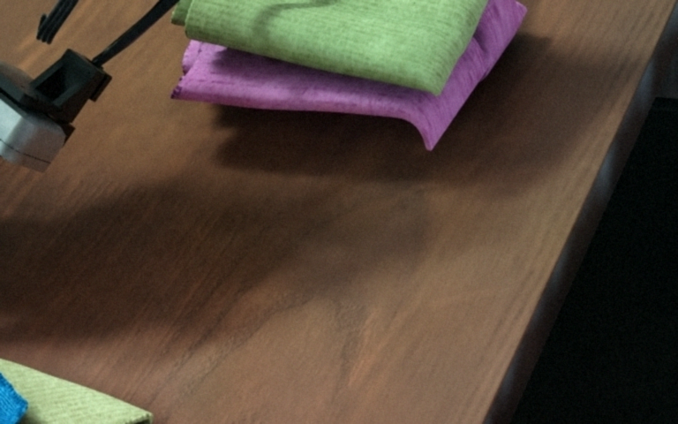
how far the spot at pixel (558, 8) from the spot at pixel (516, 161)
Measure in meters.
0.14

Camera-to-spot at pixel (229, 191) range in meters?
1.21

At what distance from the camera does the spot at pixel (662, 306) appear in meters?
2.24

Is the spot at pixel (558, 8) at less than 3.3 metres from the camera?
Yes

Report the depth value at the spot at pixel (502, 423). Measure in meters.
1.08

